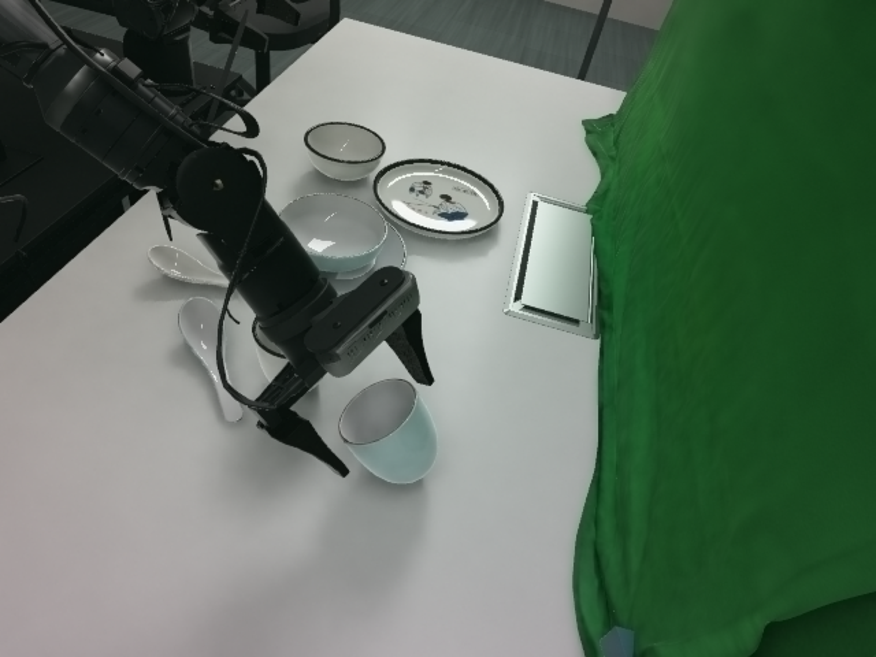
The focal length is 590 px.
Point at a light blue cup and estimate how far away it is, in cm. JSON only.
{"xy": [370, 423], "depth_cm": 53.0}
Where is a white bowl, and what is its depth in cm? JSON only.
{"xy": [342, 144], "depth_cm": 88.1}
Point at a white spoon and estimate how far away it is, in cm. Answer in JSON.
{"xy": [171, 262], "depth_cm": 65.8}
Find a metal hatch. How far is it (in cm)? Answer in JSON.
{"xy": [550, 229], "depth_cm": 85.9}
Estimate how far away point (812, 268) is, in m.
0.350
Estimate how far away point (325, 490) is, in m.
0.509
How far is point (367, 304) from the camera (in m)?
0.384
